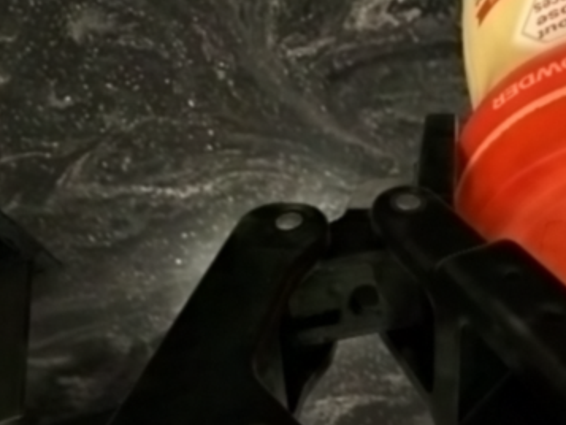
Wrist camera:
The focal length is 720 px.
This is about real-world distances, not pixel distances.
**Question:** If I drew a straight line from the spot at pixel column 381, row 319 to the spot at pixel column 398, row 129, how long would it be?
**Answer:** 242 mm

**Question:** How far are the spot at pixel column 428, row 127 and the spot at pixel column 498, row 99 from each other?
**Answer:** 20 mm

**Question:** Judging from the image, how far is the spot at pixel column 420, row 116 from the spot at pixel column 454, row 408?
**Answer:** 256 mm

